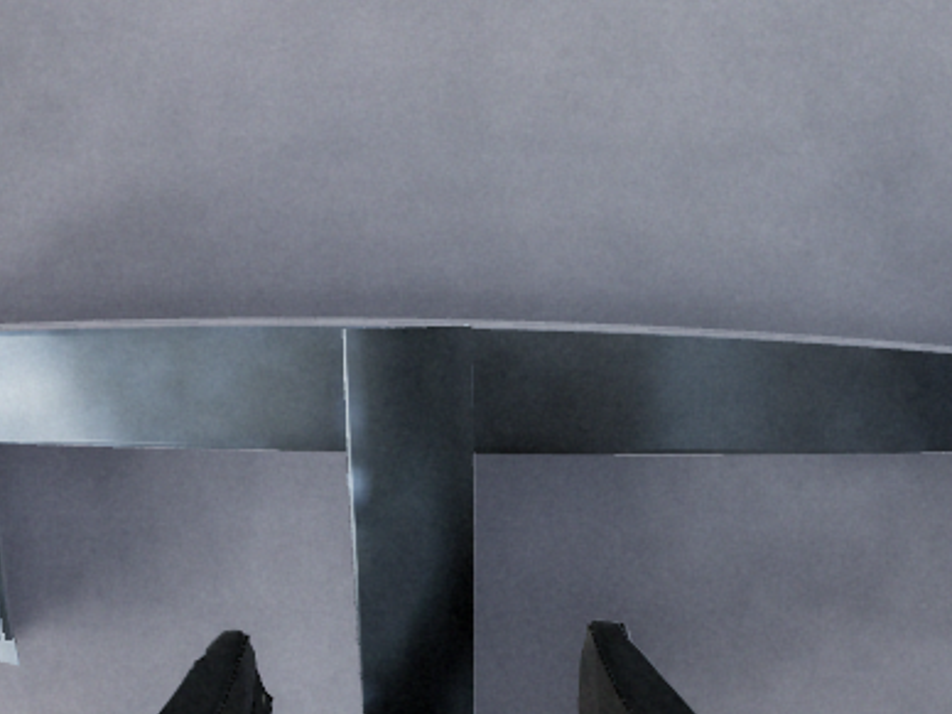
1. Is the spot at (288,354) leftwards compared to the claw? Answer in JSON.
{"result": true}
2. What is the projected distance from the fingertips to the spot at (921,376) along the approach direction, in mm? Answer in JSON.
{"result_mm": 13}
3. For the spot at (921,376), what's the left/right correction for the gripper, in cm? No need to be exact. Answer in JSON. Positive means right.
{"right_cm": 8}
